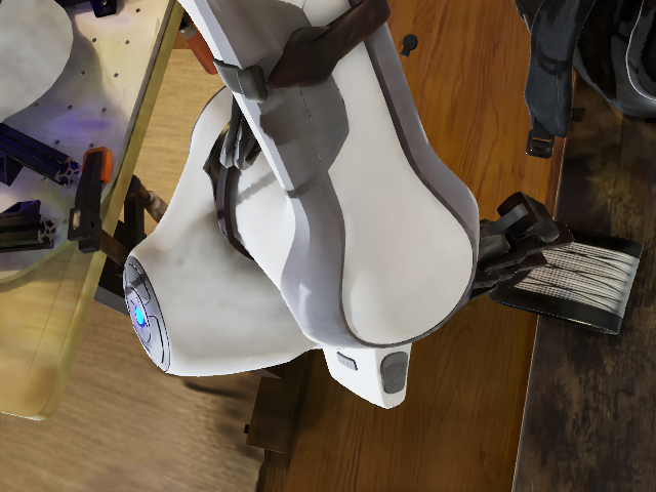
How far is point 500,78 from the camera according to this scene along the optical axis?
1627mm

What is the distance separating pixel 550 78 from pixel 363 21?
0.439 m

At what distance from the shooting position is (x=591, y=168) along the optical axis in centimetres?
70.2

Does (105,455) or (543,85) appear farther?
(105,455)

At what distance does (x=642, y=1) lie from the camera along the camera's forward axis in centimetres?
57.5

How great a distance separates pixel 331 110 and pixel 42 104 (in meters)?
0.568

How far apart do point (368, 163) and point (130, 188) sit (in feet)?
1.612

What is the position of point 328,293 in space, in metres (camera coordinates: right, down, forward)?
(0.000, 0.020, 0.307)

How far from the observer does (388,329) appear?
0.325m

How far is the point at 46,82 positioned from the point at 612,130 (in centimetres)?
54.9

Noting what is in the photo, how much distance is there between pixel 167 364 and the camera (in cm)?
39.6

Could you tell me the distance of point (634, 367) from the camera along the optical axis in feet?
2.066

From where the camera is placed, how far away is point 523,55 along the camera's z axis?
5.356ft

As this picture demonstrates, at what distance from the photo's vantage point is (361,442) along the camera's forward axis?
4.676ft

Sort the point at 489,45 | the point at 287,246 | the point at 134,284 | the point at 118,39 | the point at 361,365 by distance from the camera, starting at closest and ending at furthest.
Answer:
the point at 287,246
the point at 134,284
the point at 361,365
the point at 118,39
the point at 489,45

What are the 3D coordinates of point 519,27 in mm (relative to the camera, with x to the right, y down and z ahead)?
(437, -500, 1661)

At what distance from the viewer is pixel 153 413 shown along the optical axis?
1.546 meters

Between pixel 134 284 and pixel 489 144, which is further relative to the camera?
pixel 489 144

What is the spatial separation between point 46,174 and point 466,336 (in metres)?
0.970

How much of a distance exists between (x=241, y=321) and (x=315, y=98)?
0.172 metres

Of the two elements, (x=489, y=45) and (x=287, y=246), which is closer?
(x=287, y=246)

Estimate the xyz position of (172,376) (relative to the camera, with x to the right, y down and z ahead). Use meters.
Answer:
(-0.334, 0.281, 1.564)

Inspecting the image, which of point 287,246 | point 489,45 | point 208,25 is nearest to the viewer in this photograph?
point 208,25
